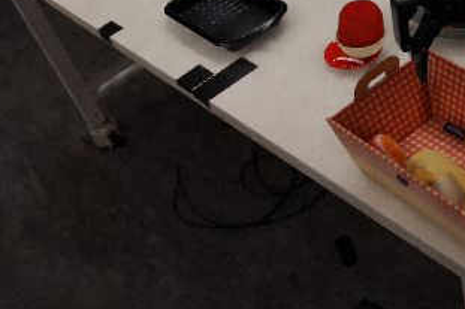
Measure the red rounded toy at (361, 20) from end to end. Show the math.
Actual size ≈ 7.3 cm
Edges: (361, 0), (361, 47)
Size in the image = 47 − 0 = 47 px
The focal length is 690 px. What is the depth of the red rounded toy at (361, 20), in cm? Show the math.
Distance = focal length × actual size ÷ size in the image = 690 × 7.3 ÷ 47 = 107.2 cm
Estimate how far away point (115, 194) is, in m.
2.137
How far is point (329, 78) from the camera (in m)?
1.103
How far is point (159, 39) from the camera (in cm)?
129.1
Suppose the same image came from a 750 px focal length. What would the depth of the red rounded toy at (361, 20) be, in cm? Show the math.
Distance = focal length × actual size ÷ size in the image = 750 × 7.3 ÷ 47 = 116.5 cm
